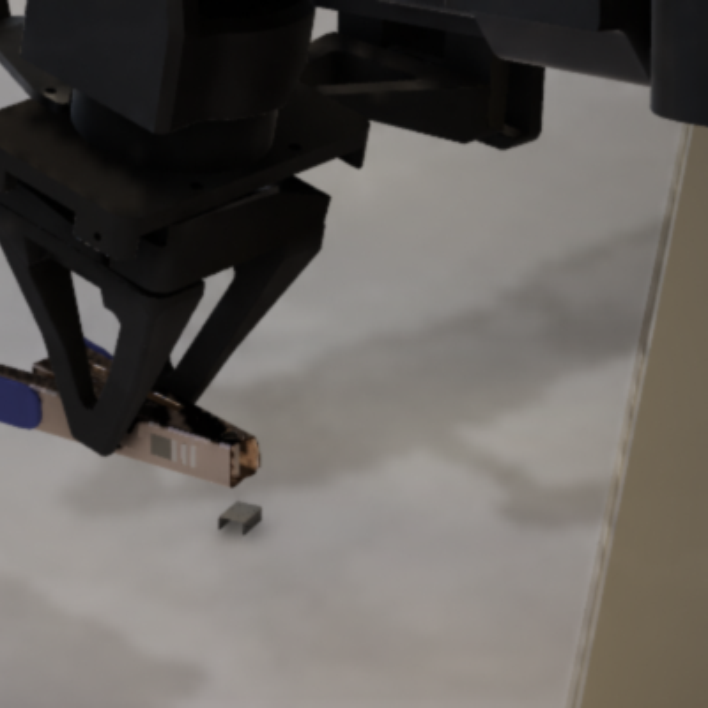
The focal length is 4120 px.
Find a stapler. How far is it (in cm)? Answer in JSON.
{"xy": [151, 441], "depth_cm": 117.6}
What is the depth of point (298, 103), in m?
1.165
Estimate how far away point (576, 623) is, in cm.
121.6
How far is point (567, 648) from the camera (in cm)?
120.1
